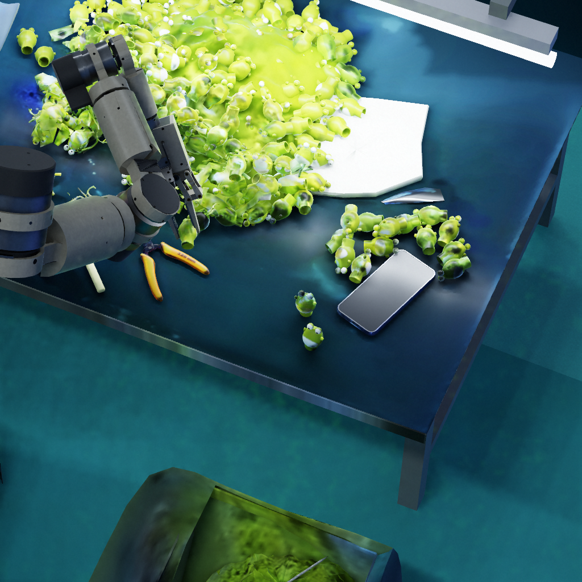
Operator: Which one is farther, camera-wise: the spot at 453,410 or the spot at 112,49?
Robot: The spot at 453,410
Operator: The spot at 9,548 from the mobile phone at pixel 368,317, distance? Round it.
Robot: 1.0 m
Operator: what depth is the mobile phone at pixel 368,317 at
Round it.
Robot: 3.7 m
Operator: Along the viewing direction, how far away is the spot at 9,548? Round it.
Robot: 4.3 m
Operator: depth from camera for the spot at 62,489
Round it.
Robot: 4.4 m
